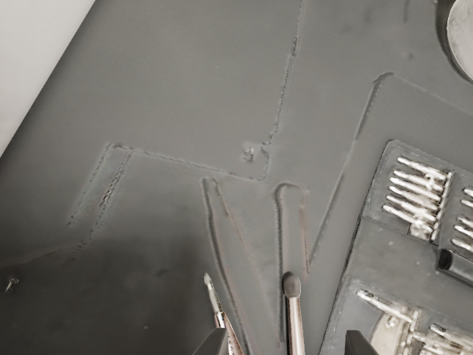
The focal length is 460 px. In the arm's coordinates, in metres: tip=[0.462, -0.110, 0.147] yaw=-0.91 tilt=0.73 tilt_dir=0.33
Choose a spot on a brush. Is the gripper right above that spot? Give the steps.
Brush: at (294, 347)
Spot straight below the gripper: (218, 319)
Offset right in the image ≈ 0.035 m
Offset up in the image ≈ -0.012 m
Image right, in the arm's axes = (cos(yaw), sin(yaw)) = (cos(-0.91), sin(-0.91)) = (0.614, -0.790)
Image up, in the arm's axes = (-sin(yaw), cos(yaw)) = (0.790, 0.614)
Move = offset right × image right + offset up × image up = 0.035 × (0.614, -0.790) + (-0.012) × (0.790, 0.614) = (0.012, -0.035) m
New position = tip + move = (0.462, -0.110) + (0.012, -0.035) = (0.474, -0.145) m
Distance to move = √(0.012² + (-0.035)²) = 0.037 m
Lined up (within 0.02 m)? 0.037 ≥ 0.02, so no
